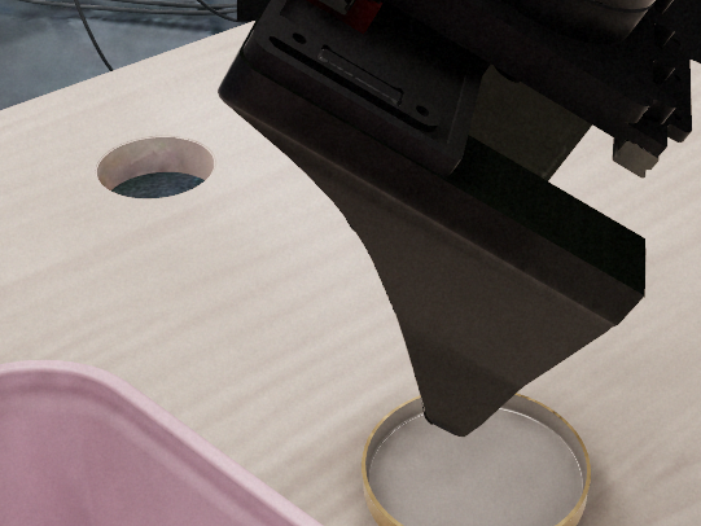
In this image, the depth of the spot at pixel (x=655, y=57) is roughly 316 mm.
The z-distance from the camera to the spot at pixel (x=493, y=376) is 329 mm.
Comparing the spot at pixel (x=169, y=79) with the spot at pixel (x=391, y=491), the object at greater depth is the spot at pixel (x=169, y=79).
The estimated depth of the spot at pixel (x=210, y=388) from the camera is 455 mm.
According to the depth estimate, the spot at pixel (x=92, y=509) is 289 mm from the camera.
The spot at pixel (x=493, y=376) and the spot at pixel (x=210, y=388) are 151 mm apart.
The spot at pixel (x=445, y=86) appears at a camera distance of 298 mm.
